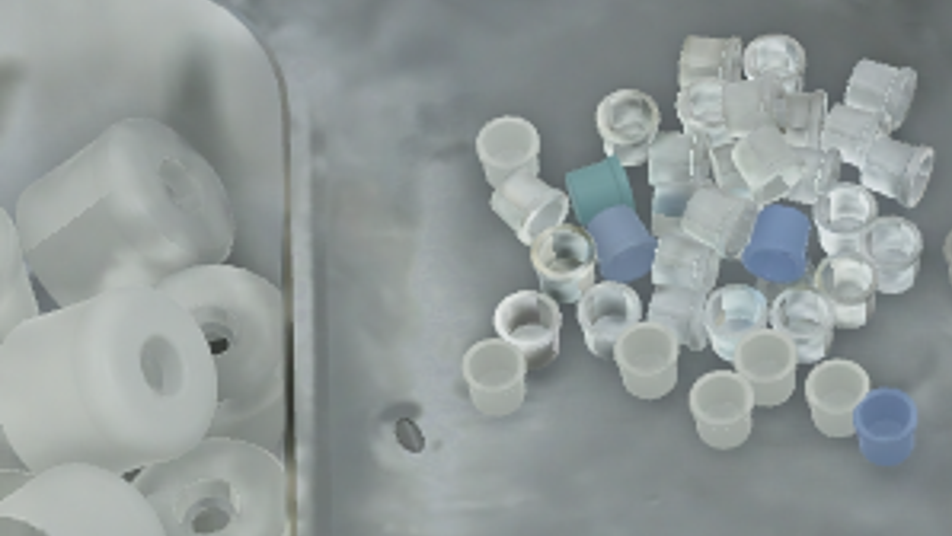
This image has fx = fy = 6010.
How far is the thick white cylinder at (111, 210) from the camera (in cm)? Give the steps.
Physical size ≈ 7.0 cm
Edge pixels: (19, 242), (216, 176)
Size in the image = √((216 − 19)² + (242 − 176)²) = 208 px
Depth = focal length × physical size ÷ size in the image = 6010 × 7.0 ÷ 208 = 202.3 cm
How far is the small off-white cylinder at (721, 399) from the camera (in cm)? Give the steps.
Physical size ≈ 2.4 cm
Edge pixels: (721, 370), (721, 449)
Size in the image = 449 − 370 = 79 px
Depth = focal length × physical size ÷ size in the image = 6010 × 2.4 ÷ 79 = 182.6 cm
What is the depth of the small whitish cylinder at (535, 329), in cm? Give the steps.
Physical size ≈ 2.4 cm
Edge pixels: (505, 296), (557, 353)
Size in the image = √((557 − 505)² + (353 − 296)²) = 77 px
Depth = focal length × physical size ÷ size in the image = 6010 × 2.4 ÷ 77 = 187.3 cm
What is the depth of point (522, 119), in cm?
188.8
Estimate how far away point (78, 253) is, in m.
1.978
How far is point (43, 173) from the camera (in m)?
2.024
